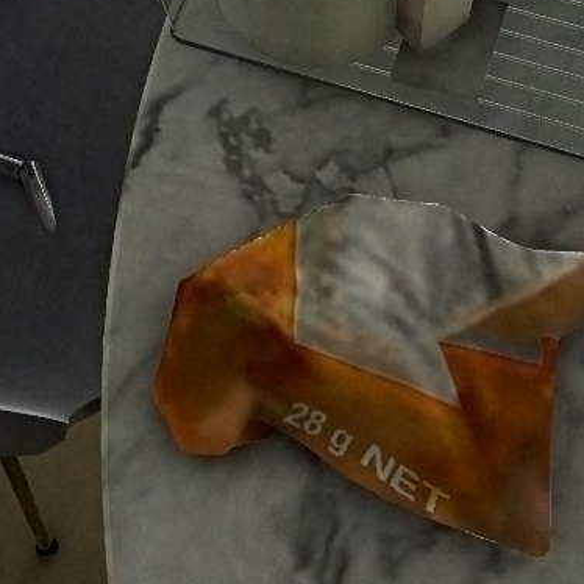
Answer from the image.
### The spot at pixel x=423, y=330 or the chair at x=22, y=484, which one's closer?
spot at pixel x=423, y=330

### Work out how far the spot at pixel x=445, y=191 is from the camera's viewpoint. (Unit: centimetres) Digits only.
34.7

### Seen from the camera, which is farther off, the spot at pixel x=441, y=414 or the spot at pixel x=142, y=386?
spot at pixel x=142, y=386

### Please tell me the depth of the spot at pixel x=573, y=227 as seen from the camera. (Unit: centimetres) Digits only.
34.0

